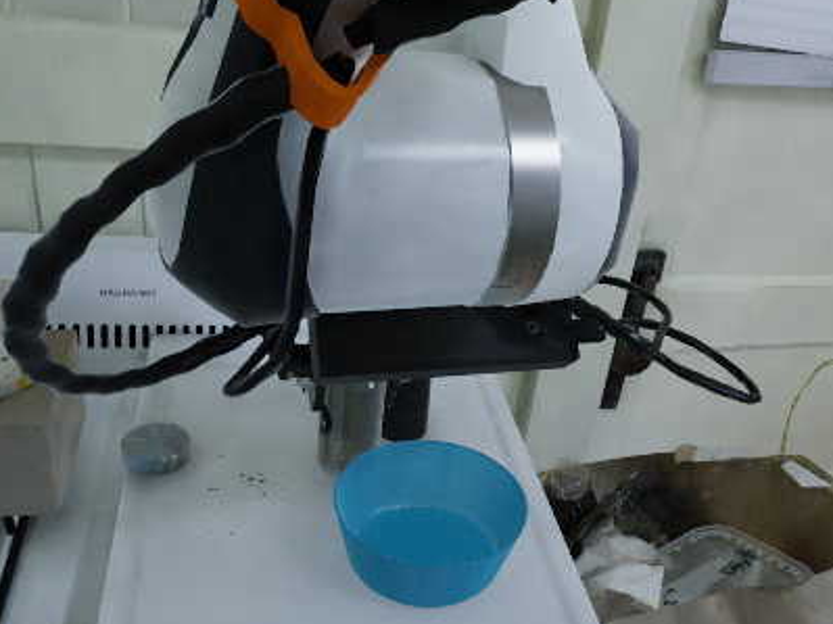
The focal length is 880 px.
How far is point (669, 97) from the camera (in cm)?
84.9
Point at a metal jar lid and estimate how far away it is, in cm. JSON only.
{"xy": [138, 447], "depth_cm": 59.8}
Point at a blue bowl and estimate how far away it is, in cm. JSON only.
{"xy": [481, 522], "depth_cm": 59.5}
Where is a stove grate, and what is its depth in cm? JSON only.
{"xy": [19, 535], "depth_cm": 58.7}
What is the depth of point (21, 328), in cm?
25.4
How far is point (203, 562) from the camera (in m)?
0.536
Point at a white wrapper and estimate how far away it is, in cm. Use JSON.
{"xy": [644, 585], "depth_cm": 82.2}
